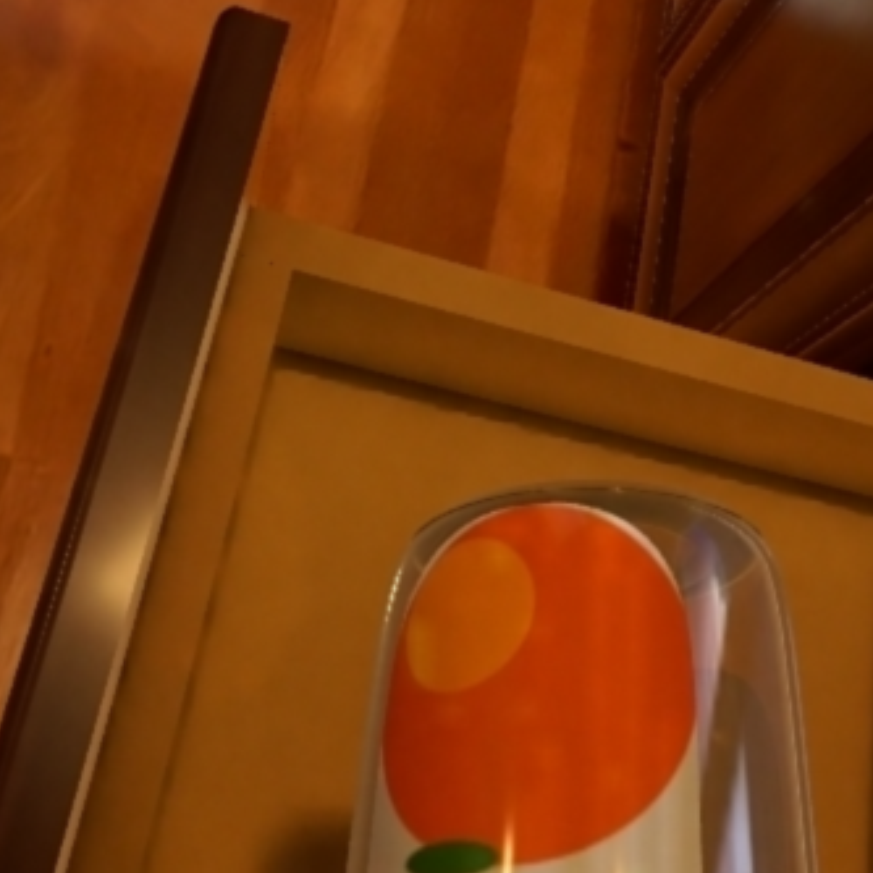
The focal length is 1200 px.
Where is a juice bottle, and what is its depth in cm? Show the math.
Position in the image: (651, 717)
Opposite edges: (348, 861), (814, 861)
Size in pixels = 814 - 348 = 466 px
Real size ≈ 5.5 cm
Distance from the camera = focal length × real size / size in pixels = 1200 × 5.5 / 466 = 14.2 cm
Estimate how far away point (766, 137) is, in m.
0.612
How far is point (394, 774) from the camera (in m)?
0.141
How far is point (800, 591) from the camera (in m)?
0.428
